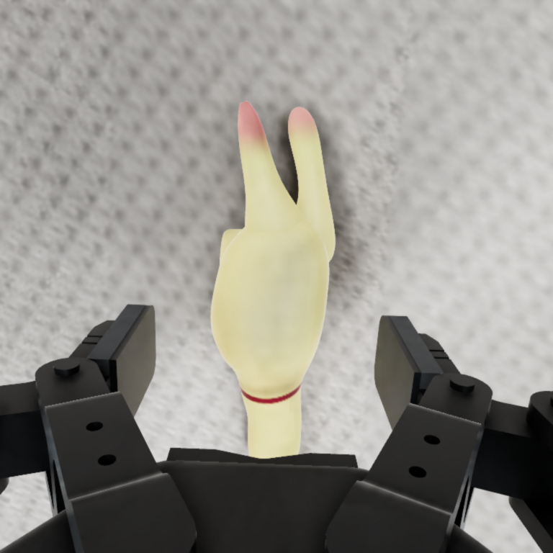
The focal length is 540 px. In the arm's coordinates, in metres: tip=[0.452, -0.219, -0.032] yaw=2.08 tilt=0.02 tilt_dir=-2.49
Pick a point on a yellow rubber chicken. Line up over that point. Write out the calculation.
Yellow rubber chicken: pixel (266, 327)
Spot straight below the gripper: (267, 320)
Offset right in the image ≈ 0.000 m
Offset up in the image ≈ -0.002 m
Image right, in the arm's axes = (cos(yaw), sin(yaw)) = (cos(2.08), sin(2.08)) = (-0.487, 0.873)
Image up, in the arm's axes = (-sin(yaw), cos(yaw)) = (-0.873, -0.487)
Move = offset right × image right + offset up × image up = 0.000 × (-0.487, 0.873) + (-0.002) × (-0.873, -0.487) = (0.002, 0.001) m
New position = tip + move = (0.452, -0.219) + (0.002, 0.001) = (0.454, -0.218) m
Length of the move = √(0.002² + 0.001²) = 0.002 m
Lined up to begin with (within 0.02 m)? 0.002 < 0.02, so yes
